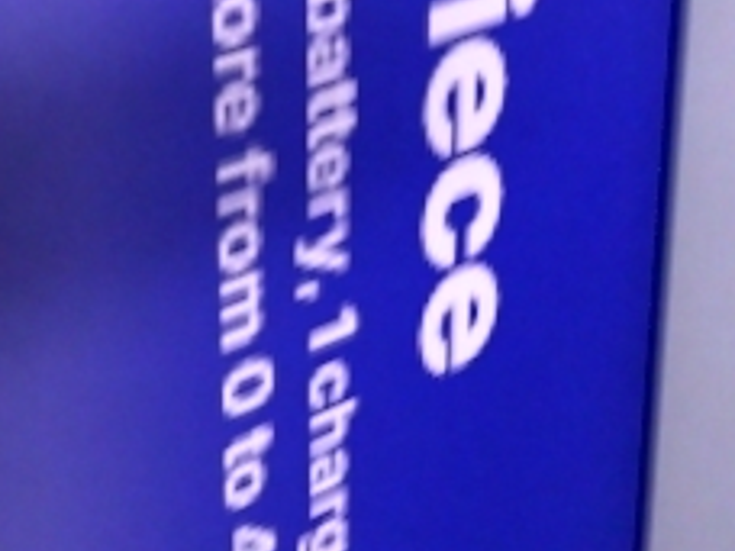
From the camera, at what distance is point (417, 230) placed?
4.69 inches

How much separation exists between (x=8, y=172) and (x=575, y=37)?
43 mm

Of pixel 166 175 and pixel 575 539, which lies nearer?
pixel 166 175

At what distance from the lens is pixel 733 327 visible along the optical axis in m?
0.142

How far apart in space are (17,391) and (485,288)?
1.43 inches

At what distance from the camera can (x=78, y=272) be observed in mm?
101

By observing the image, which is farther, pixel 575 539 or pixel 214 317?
pixel 575 539

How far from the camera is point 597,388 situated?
13.9 centimetres

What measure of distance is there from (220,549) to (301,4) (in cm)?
3.3

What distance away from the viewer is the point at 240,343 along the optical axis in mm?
111

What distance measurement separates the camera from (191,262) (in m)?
0.106

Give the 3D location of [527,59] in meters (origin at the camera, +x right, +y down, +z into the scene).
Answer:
(0.010, -0.013, 0.122)

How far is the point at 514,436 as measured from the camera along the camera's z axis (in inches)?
5.26

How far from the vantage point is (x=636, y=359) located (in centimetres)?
14.2

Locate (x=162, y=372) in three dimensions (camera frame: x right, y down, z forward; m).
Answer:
(-0.011, 0.005, 0.108)

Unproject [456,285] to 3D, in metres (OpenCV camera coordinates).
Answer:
(0.006, 0.001, 0.124)

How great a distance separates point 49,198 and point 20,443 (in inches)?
0.53

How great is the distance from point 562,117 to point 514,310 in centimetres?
1.3

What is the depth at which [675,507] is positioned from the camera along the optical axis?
14.8 cm
